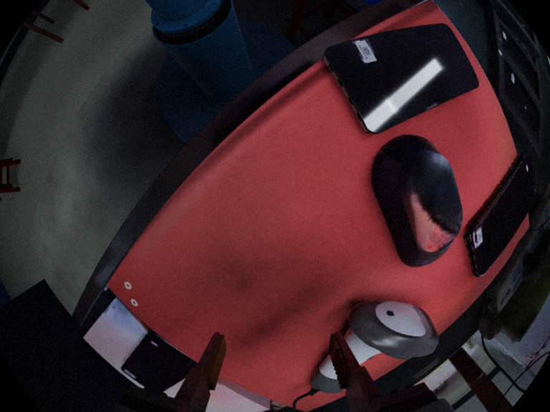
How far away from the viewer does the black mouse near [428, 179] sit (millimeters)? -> 123
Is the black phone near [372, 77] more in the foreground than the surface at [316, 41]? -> Yes.
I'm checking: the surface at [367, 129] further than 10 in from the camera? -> No.
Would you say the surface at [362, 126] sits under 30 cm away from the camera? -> Yes.
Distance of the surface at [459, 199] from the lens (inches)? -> 5.0
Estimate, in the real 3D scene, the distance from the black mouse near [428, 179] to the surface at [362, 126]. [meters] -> 0.064
